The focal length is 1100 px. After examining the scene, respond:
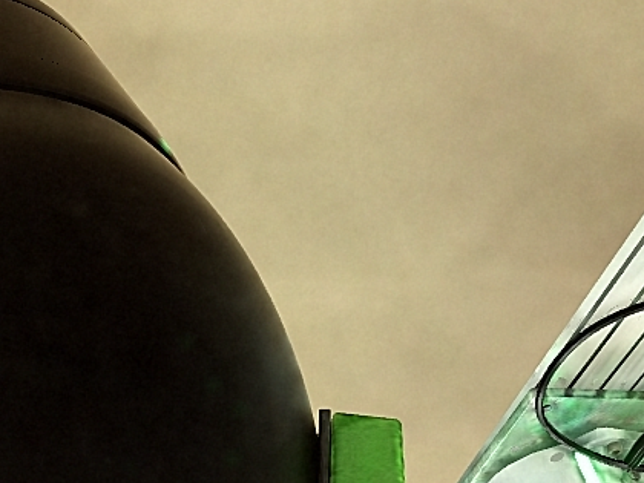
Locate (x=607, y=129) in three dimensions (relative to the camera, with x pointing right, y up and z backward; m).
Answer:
(0.122, 0.048, -0.474)

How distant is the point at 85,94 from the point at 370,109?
33.2cm

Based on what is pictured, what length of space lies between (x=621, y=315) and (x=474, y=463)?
233 mm

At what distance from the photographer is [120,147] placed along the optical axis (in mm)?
108

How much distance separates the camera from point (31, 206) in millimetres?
94

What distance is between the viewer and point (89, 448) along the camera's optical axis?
8.2 centimetres

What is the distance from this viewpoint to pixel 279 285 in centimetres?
52.0

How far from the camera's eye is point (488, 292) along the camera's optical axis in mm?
550

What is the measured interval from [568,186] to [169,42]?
0.649 feet

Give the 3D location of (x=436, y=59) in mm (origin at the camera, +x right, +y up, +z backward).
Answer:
(44, 70, -428)

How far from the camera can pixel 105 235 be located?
0.314ft

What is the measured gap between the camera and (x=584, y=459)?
3.034 feet

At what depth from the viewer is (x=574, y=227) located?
0.522 meters

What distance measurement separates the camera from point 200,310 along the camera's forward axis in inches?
3.80

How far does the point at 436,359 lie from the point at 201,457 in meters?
0.510

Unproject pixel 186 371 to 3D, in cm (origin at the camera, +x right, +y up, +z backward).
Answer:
(-1.1, -1.1, -9.1)
